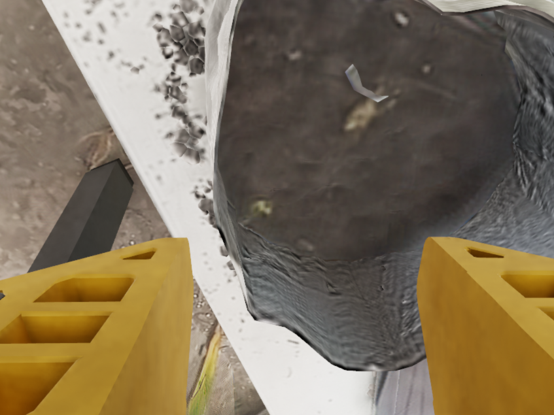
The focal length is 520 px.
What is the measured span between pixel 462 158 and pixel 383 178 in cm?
2.8

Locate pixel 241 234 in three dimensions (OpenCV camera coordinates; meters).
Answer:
(-0.012, 0.010, 0.184)

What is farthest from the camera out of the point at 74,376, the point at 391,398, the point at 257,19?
the point at 391,398

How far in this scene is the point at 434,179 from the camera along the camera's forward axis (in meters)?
0.188

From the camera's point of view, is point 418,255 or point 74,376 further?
point 418,255

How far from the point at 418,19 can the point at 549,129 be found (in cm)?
5.3

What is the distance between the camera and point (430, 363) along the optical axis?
93 millimetres

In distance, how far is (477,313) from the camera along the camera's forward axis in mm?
71

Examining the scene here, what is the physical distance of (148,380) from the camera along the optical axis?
0.060m

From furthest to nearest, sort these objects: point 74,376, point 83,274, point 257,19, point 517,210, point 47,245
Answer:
point 47,245 > point 517,210 > point 257,19 > point 83,274 > point 74,376

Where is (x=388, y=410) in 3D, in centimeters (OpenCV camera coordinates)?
(7.4, 13.5, 34.7)

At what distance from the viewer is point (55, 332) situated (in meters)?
0.063

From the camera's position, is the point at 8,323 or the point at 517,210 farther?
the point at 517,210

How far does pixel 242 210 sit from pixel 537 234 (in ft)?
0.317

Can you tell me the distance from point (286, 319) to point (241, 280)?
2.3 cm

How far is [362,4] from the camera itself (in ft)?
0.507

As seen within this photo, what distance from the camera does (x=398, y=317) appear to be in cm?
17.4

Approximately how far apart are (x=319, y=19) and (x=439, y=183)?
0.072 meters

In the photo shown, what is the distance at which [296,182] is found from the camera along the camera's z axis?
0.183m

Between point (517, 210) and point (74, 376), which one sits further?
point (517, 210)

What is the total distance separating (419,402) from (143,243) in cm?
30.4

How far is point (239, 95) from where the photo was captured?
16.8 centimetres

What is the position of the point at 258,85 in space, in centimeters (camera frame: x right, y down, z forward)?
(-0.6, -3.9, 16.7)
